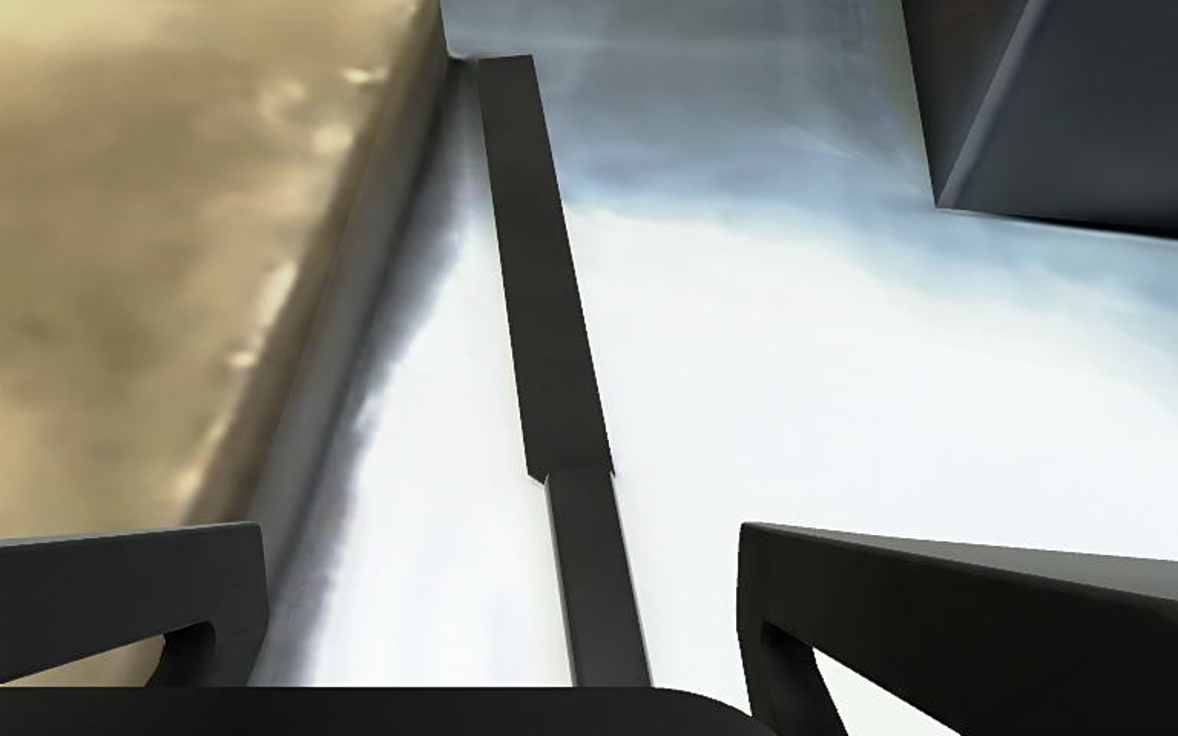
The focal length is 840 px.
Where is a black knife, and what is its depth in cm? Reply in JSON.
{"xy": [579, 545], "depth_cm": 21.2}
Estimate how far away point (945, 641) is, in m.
0.05
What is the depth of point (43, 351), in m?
0.21
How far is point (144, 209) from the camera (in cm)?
24.1
